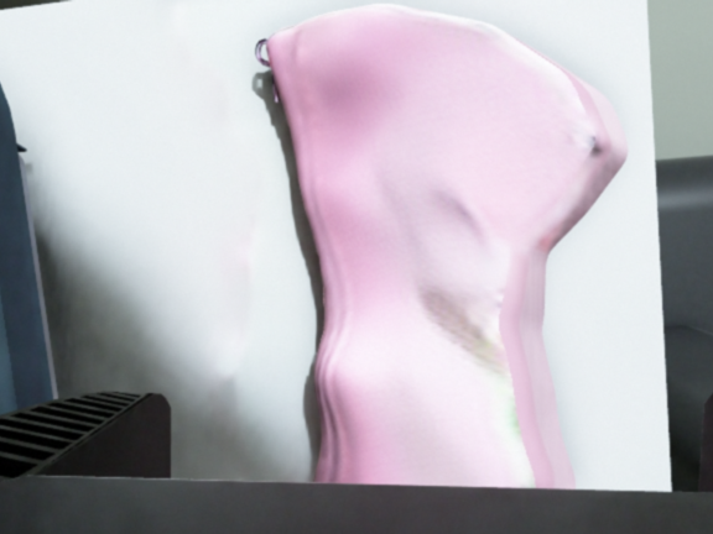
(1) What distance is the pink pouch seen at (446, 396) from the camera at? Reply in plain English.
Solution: The camera's distance to the pink pouch seen at (446, 396) comes out to 196 mm.
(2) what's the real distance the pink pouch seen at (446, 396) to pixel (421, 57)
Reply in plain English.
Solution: The distance from the pink pouch seen at (446, 396) to pixel (421, 57) is 93 mm.
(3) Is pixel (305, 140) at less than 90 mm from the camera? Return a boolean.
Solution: false
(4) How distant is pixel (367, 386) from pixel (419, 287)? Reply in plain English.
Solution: Pixel (419, 287) and pixel (367, 386) are 31 mm apart.
